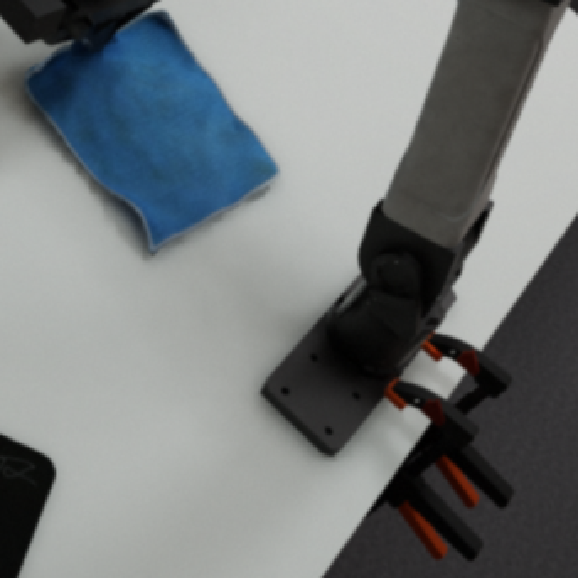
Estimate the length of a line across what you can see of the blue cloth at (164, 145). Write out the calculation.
Physical span: about 16.0 cm
Edge pixels: (96, 52), (215, 215)
Apparent span = sqrt((215 - 96)^2 + (215 - 52)^2) = 202 px
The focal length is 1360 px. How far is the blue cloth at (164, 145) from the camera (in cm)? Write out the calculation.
Distance = focal length * physical span / apparent span = 1360 * 16.0 / 202 = 107.7 cm
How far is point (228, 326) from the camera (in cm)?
95.8
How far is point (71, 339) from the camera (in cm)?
89.2
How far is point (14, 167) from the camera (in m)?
0.953
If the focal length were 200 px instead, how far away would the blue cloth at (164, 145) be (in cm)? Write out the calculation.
Distance = focal length * physical span / apparent span = 200 * 16.0 / 202 = 15.8 cm
